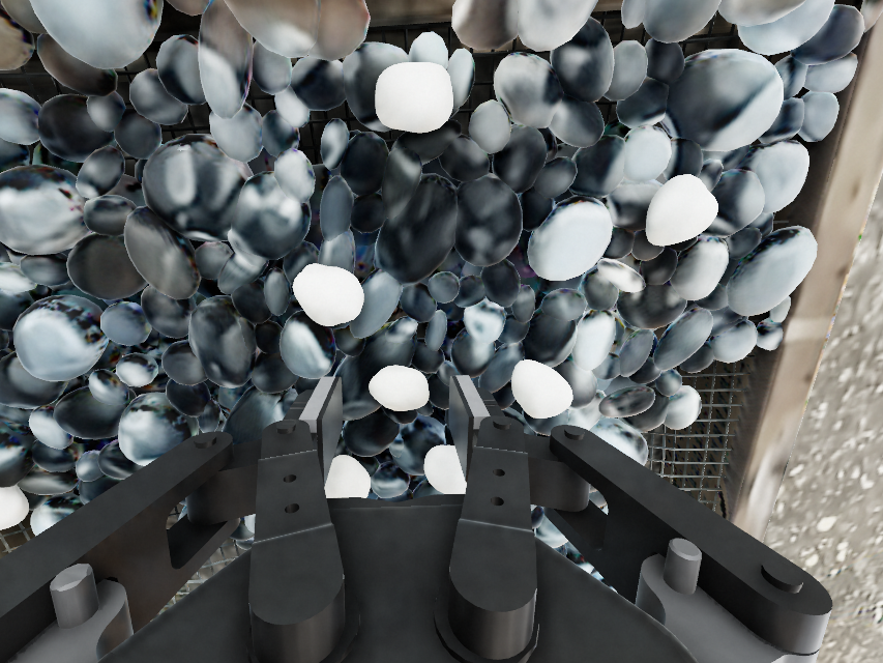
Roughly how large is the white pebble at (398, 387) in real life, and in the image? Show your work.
Actual span ≈ 2.3 cm
Opposite edges: (370, 381), (428, 395)
Apparent span = √((428 - 370)² + (395 - 381)²) = 60 px
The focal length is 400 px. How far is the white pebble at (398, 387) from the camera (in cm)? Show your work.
Depth = focal length · actual span / apparent span = 400 · 2.3 / 60 = 15.3 cm
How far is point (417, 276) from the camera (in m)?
0.15
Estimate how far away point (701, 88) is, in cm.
13.0
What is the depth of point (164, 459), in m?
0.09
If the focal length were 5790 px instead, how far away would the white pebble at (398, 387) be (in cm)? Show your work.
Depth = focal length · actual span / apparent span = 5790 · 2.3 / 60 = 221.9 cm
